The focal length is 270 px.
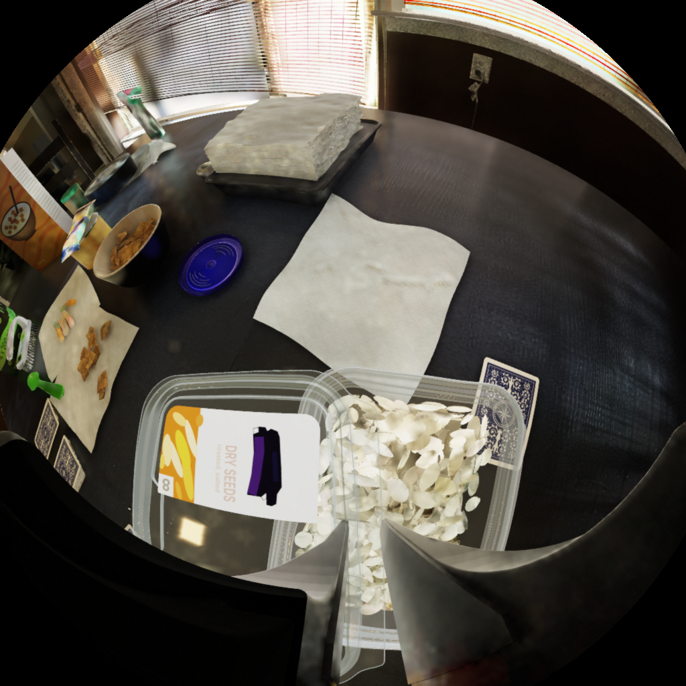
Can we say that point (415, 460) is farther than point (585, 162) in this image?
No

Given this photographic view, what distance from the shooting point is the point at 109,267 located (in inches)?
9.78

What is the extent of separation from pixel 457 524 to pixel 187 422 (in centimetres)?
18.4

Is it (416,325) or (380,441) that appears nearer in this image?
(380,441)

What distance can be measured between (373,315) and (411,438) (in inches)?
4.72

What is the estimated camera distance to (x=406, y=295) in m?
0.244

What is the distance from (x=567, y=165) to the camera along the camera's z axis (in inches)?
25.02

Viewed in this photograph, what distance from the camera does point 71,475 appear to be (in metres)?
0.186

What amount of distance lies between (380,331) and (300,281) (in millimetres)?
93

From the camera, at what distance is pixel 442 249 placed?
259mm

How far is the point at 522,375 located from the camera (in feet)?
0.681

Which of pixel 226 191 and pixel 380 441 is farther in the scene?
pixel 226 191

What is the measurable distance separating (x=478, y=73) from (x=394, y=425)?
107.9 cm

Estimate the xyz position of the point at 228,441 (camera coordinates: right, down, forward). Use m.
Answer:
(-0.056, 0.048, 0.118)

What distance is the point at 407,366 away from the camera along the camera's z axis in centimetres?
22.0

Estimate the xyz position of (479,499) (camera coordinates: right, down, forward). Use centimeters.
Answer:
(8.9, 10.2, 14.0)

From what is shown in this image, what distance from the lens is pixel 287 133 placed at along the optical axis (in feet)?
0.805
